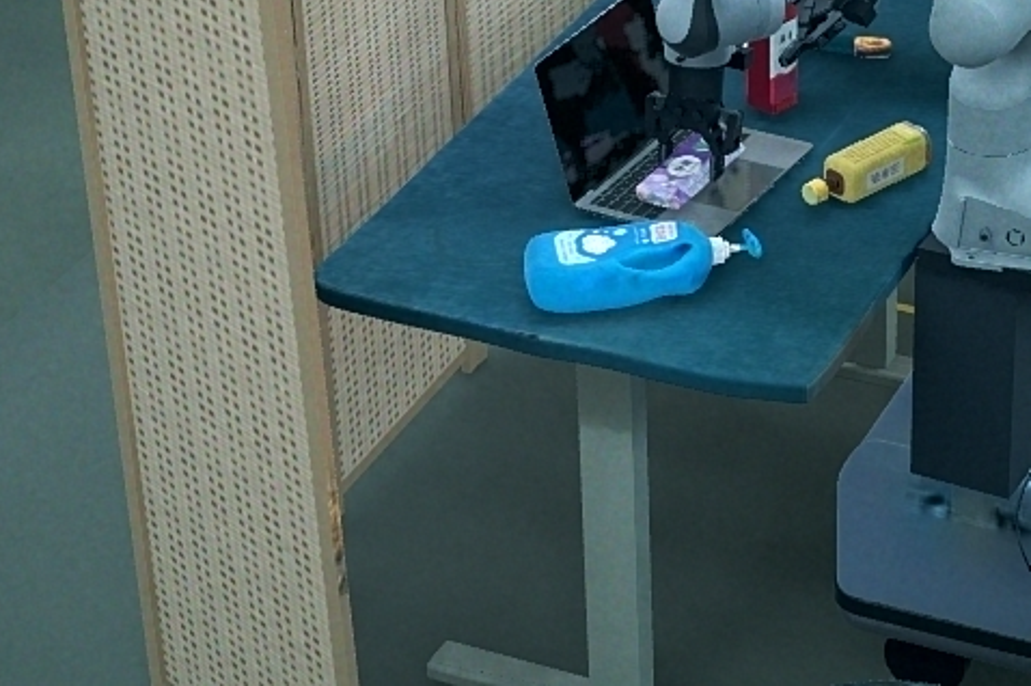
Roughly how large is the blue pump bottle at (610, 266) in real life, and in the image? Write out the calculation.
True size ≈ 24.4 cm
Opposite edges: (524, 276), (713, 255)
Apparent size = sqrt((713 - 524)^2 + (276 - 255)^2) = 190 px
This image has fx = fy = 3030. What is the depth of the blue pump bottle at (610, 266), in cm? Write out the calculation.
Depth = focal length * true size / apparent size = 3030 * 24.4 / 190 = 389.1 cm
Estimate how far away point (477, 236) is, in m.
4.056
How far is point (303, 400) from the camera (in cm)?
379.1
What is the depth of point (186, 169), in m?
3.824
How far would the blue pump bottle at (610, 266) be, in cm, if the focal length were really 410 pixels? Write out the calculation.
Depth = focal length * true size / apparent size = 410 * 24.4 / 190 = 52.7 cm
